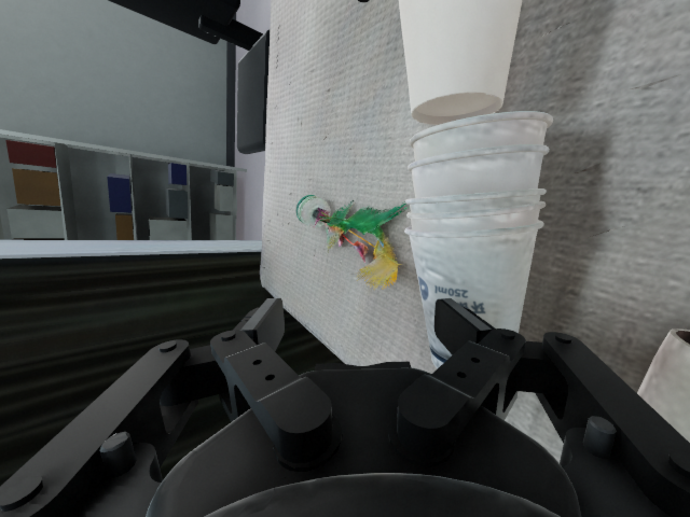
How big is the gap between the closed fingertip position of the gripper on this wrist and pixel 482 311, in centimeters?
6.5

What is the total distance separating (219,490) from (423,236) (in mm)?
121

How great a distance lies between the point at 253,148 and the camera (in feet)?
4.15

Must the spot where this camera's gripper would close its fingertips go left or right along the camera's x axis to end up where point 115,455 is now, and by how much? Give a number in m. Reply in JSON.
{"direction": "left", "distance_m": 0.060}

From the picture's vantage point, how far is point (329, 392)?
7.4cm

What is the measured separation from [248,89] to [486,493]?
152.4 cm

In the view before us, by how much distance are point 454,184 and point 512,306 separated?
7.1 centimetres

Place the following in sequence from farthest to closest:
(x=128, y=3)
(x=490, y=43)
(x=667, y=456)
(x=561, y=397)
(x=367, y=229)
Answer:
(x=128, y=3), (x=367, y=229), (x=490, y=43), (x=561, y=397), (x=667, y=456)

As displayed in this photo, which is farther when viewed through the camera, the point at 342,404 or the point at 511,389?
the point at 511,389

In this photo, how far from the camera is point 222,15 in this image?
1.06 meters

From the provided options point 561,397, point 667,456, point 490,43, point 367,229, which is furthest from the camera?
point 367,229

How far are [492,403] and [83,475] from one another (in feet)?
0.33

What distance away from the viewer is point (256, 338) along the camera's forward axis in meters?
0.11

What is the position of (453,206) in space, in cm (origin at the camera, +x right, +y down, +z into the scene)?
(5.5, -2.5, 12.6)

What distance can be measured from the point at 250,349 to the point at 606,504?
0.09 metres

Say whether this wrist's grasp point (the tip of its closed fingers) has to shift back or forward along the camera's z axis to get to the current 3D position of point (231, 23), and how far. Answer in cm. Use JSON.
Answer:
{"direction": "forward", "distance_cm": 97.4}

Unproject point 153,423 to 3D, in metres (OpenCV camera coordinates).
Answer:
(-0.053, 0.047, 0.080)

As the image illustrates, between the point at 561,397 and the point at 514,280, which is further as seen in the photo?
the point at 514,280

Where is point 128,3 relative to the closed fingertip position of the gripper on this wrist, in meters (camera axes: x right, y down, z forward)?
(-0.808, -0.987, 0.929)

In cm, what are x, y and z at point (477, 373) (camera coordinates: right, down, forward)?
(3.7, 3.1, 6.9)

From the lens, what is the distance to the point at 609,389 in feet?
0.22

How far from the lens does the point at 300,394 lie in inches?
2.47

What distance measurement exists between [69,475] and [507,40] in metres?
0.21

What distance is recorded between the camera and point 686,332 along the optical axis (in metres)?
0.10

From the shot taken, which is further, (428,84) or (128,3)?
(128,3)

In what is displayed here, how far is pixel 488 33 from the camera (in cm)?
11.7

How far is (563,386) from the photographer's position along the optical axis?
88mm
